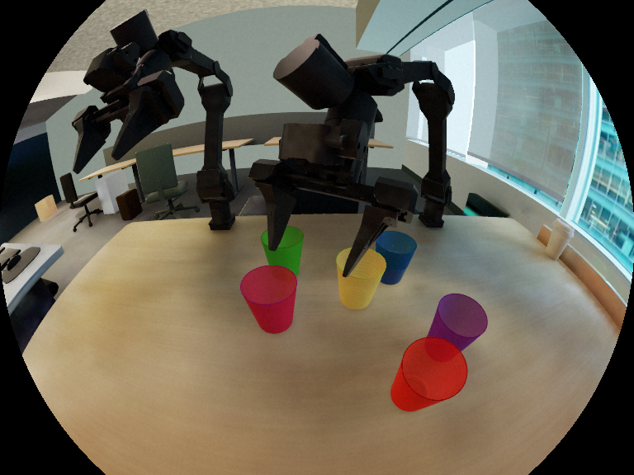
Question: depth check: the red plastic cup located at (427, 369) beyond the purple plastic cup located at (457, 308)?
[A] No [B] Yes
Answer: A

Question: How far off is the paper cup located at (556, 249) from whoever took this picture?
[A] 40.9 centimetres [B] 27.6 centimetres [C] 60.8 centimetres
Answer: A

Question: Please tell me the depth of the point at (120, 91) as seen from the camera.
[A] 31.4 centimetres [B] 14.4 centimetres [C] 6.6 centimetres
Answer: B

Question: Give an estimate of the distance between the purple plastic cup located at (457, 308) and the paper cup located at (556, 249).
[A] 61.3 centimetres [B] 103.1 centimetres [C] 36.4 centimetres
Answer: A

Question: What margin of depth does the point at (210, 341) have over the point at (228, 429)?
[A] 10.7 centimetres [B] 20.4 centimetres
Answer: A

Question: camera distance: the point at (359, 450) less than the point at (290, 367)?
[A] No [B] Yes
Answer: B

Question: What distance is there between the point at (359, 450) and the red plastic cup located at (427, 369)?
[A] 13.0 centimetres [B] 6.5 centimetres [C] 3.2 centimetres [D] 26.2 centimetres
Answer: A

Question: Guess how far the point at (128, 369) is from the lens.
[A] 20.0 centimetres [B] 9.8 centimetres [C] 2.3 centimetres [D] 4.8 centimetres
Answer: A

